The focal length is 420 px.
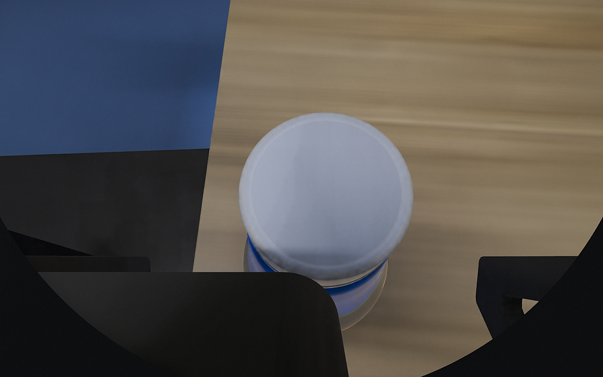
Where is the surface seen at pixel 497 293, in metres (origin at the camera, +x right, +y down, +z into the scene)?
(0.052, 0.028, 0.111)

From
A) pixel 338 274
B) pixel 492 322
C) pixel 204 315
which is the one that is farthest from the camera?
pixel 492 322

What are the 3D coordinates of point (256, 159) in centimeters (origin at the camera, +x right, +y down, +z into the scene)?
(-1.0, -0.7, 9.8)

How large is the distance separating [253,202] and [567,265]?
2.60 inches

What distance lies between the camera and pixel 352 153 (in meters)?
0.098

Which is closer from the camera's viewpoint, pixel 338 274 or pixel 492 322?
pixel 338 274

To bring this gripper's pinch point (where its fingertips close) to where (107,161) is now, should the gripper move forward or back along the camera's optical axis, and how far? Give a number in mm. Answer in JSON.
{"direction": "forward", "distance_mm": 721}

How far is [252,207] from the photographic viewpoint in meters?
0.095

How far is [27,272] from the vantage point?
0.015 metres

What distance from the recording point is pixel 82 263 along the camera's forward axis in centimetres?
8.7

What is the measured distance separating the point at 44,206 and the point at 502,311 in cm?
90.0

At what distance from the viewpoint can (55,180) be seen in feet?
2.736

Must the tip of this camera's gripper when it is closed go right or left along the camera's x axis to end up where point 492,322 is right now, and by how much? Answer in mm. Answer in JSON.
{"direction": "right", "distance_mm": 48}

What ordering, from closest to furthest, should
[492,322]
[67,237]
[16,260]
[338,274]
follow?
[16,260], [338,274], [492,322], [67,237]

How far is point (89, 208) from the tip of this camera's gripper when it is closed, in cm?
80.8

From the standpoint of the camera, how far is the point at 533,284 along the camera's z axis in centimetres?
9.5

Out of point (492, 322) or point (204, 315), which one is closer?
point (204, 315)

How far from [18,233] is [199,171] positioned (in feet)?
1.246

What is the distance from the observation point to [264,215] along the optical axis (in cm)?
9.4

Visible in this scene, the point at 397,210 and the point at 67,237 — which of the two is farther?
the point at 67,237

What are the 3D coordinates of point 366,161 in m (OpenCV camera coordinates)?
(0.015, -0.006, 0.098)

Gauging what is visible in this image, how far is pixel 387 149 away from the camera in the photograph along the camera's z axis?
0.323 ft

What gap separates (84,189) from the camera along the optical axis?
2.717 feet

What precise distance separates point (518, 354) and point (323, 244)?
0.077 metres

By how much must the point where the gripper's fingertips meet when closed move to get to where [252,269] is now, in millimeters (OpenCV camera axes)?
(-23, 6, 44)

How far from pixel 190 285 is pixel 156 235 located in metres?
0.806

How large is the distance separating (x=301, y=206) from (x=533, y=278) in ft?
0.180
